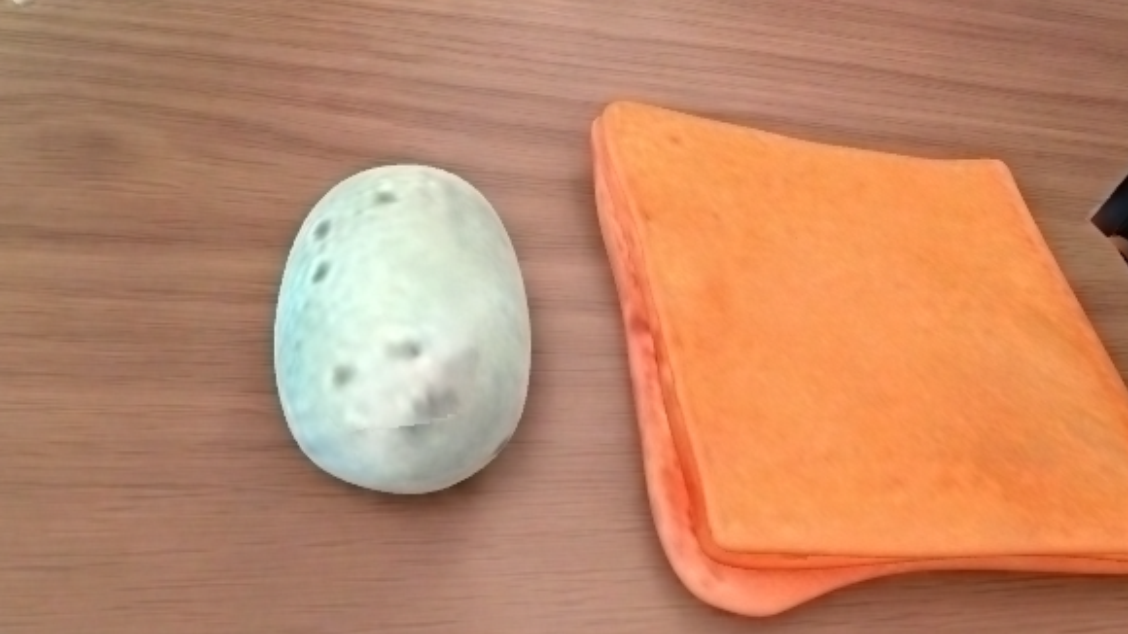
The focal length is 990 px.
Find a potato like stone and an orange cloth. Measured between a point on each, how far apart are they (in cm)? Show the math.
Potato like stone: at (370, 380), depth ≈ 14.4 cm
Orange cloth: at (959, 401), depth ≈ 19.3 cm
Gap in the image plane ≈ 10.5 cm
Depth gap = 19.3 - 14.4 = 4.9 cm
Total distance = √(gap in the image plane² + depth gap²) = √(10.5² + 4.9²) = 11.6 cm
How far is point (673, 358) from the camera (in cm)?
18.3
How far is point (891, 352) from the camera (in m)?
0.197
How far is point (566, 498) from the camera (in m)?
0.172
